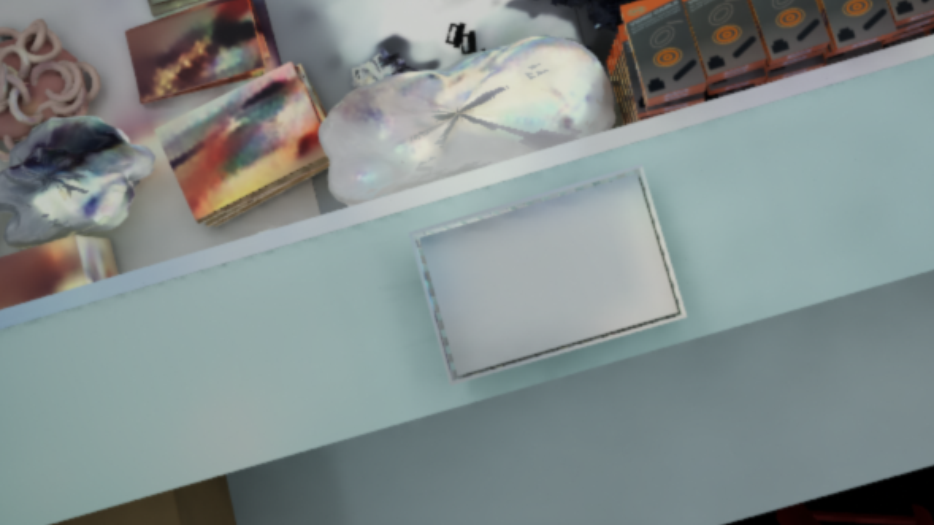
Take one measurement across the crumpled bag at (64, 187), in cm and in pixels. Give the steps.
Real span ≈ 29.4 cm
Edge pixels: (16, 247), (114, 127)
Span in the image = √((114 - 16)² + (247 - 127)²) = 155 px
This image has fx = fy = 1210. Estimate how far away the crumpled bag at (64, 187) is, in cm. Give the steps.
Depth = focal length · real span / span in the image = 1210 · 29.4 / 155 = 229.5 cm
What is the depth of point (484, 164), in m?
2.162
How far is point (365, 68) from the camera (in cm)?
244.6
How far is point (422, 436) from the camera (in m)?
2.373
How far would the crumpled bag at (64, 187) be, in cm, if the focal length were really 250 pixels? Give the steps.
Depth = focal length · real span / span in the image = 250 · 29.4 / 155 = 47.4 cm
